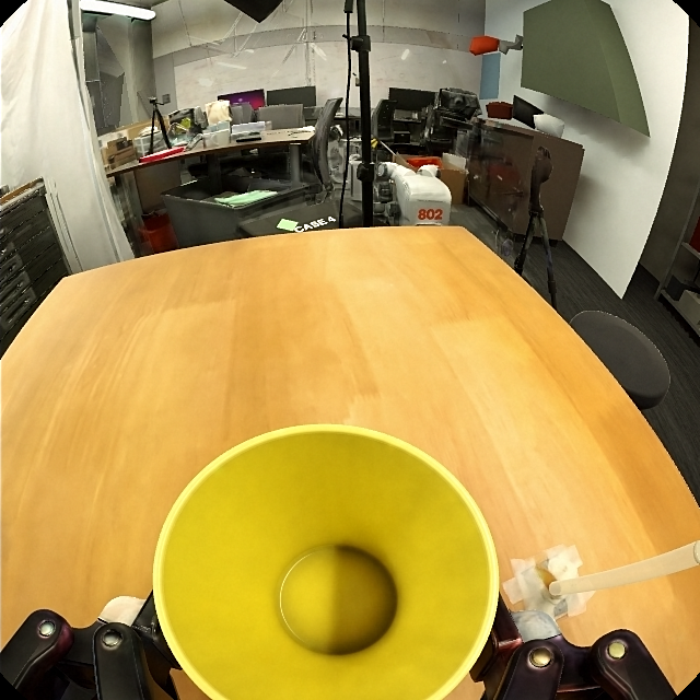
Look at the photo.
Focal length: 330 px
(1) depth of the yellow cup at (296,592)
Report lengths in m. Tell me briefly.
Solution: The camera is 0.113 meters from the yellow cup at (296,592).
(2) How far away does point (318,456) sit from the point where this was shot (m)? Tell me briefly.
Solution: Close to 0.091 meters.
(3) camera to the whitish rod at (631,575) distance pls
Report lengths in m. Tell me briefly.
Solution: I'd say 0.061 meters.
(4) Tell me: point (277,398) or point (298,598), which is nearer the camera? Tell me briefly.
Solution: Should be point (298,598).
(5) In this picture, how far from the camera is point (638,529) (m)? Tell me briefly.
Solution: 0.118 meters, roughly.
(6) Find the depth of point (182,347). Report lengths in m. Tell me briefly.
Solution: 0.233 meters or so.
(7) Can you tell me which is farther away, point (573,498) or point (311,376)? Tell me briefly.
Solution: That's point (311,376).
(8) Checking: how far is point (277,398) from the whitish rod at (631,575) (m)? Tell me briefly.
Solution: About 0.201 meters.
